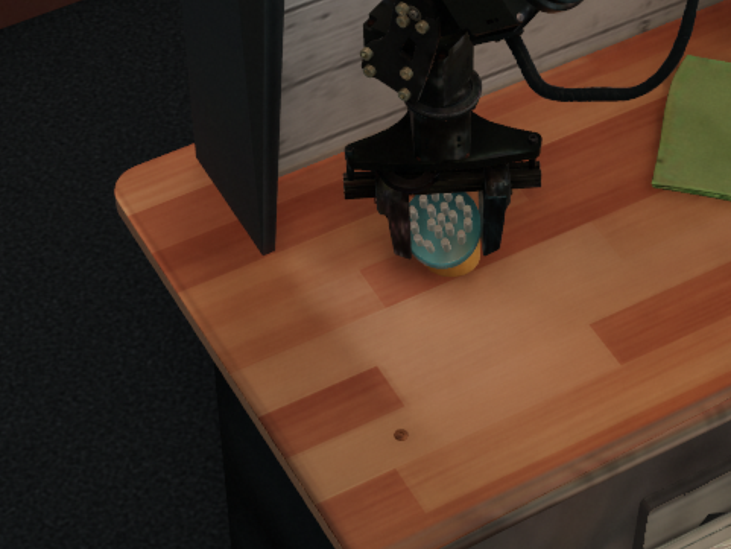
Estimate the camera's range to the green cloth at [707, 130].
Around 1248 millimetres.
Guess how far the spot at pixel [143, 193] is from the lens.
Around 1223 millimetres.
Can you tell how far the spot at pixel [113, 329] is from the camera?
Around 1869 millimetres.
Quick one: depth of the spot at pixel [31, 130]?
Around 2022 millimetres.
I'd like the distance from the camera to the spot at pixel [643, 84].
Around 923 millimetres.
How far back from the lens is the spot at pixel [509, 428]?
Around 1117 millimetres.
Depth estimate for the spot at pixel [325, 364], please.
Around 1144 millimetres.
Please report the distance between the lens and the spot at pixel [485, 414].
Around 1123 millimetres.
